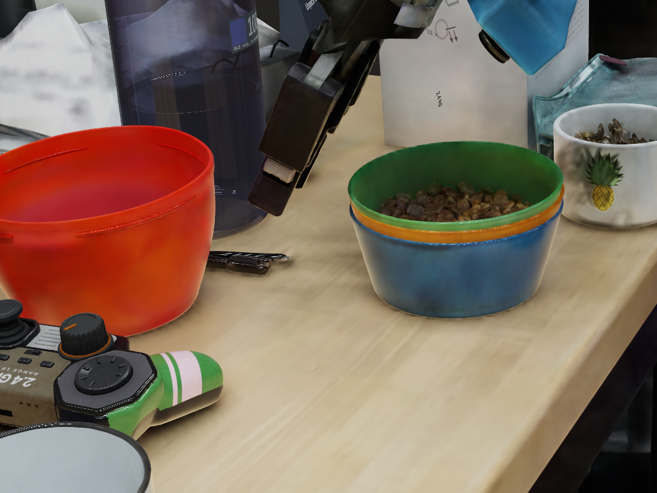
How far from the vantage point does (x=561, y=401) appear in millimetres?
640

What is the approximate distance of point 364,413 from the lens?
0.62 metres

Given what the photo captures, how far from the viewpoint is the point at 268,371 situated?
665 mm

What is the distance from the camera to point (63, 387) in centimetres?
58.7

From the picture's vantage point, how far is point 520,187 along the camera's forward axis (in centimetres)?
75.8

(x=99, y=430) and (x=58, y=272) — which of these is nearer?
(x=99, y=430)

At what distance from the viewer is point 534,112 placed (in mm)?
893

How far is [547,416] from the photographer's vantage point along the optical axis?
0.62 m

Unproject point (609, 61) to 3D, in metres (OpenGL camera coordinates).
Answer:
(0.215, 0.142, -0.997)

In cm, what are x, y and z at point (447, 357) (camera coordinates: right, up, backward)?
(6.1, -5.7, -66.7)

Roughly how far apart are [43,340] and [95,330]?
3.6cm

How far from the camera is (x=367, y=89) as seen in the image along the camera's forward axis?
1.09 meters

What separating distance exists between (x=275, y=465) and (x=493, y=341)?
151 millimetres

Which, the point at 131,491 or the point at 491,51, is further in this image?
the point at 491,51

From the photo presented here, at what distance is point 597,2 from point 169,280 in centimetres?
117.9

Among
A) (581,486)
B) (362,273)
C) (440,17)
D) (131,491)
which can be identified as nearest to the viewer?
(131,491)

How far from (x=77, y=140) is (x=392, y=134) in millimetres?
268
